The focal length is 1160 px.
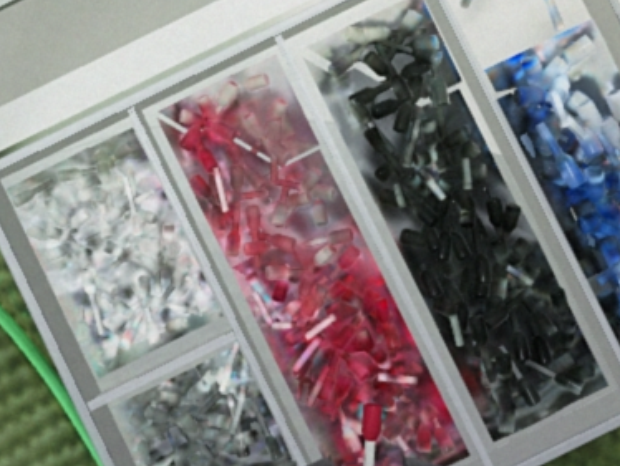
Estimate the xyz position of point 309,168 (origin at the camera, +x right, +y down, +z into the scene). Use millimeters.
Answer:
(0, -15, 264)

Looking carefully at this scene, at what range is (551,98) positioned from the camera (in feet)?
0.850

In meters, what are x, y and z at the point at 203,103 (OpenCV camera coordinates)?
(-0.024, -0.029, 0.259)

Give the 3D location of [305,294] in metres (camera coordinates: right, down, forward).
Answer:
(-0.001, 0.014, 0.261)

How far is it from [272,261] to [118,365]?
43mm

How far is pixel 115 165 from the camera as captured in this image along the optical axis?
0.864 feet

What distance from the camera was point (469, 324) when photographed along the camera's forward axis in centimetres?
26.1

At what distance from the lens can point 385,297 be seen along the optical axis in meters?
0.264

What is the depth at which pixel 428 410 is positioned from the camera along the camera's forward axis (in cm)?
26.2

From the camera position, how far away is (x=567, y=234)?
0.268 meters

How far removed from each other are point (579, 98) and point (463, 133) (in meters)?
0.028

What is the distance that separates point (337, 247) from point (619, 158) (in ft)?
0.223

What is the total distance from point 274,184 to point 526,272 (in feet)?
0.196

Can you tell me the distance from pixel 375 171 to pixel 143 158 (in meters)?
0.053

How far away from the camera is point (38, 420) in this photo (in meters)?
0.277

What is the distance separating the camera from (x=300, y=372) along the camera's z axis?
0.262 meters

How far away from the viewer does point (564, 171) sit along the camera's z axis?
26.0cm
